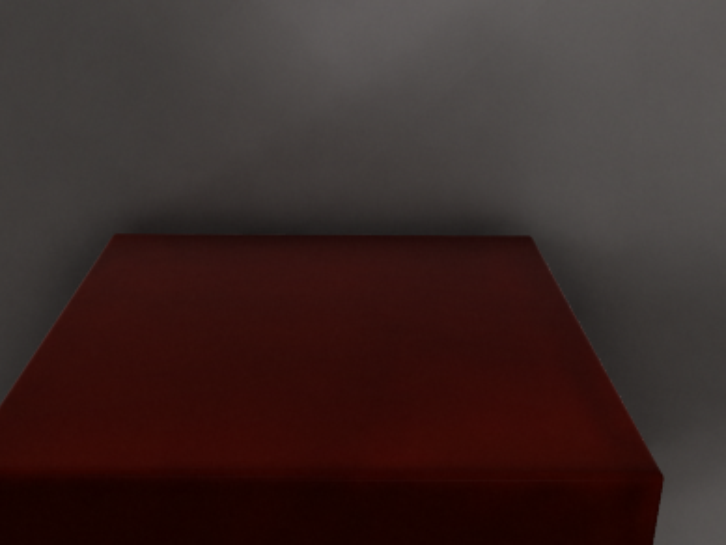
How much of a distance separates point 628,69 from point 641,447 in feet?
0.169

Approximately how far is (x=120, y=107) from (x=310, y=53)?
22 millimetres

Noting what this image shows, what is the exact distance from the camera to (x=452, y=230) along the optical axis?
11.3cm

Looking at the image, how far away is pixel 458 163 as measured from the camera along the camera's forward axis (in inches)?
4.34

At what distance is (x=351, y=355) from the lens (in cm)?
8.4

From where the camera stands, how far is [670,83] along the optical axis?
0.107m

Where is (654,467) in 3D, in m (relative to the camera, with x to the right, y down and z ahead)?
(0.021, 0.014, 0.068)

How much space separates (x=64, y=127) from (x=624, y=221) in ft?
0.217

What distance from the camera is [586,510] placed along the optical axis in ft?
0.222

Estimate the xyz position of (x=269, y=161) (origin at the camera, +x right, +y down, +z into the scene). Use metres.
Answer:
(-0.011, -0.013, 0.110)

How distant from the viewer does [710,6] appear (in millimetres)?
104

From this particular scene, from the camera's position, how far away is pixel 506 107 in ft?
0.354

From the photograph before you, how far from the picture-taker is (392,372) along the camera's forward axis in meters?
0.081

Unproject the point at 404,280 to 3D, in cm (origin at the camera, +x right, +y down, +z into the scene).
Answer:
(0.4, 0.1, 10.0)

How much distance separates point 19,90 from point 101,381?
4.4cm

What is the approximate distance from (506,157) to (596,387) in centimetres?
3.9

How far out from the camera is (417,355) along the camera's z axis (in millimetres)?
84

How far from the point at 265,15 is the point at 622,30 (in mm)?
39
